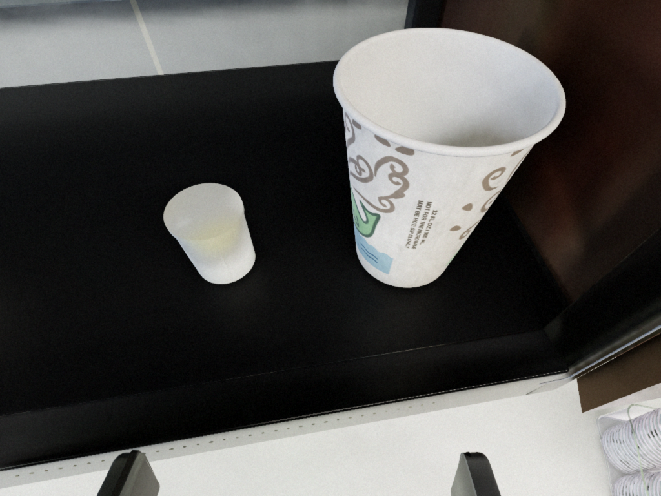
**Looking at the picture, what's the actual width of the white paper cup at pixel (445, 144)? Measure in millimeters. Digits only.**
83

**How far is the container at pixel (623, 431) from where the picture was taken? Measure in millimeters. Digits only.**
696

